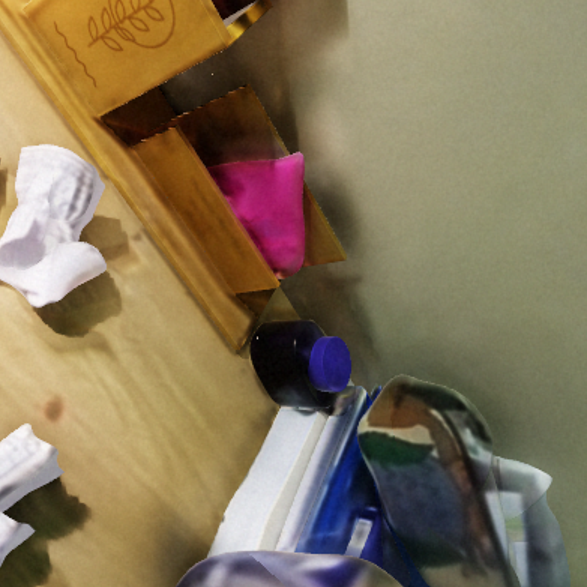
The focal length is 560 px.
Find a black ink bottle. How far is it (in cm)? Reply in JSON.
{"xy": [287, 341], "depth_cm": 39.7}
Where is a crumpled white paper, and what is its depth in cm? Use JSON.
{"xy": [48, 255], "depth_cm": 30.0}
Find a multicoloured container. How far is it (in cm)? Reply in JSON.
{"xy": [448, 493], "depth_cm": 36.4}
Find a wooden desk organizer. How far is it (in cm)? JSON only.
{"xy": [156, 14], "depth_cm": 27.6}
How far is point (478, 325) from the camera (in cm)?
38.9
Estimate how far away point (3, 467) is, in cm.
25.3
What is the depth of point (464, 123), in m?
0.304
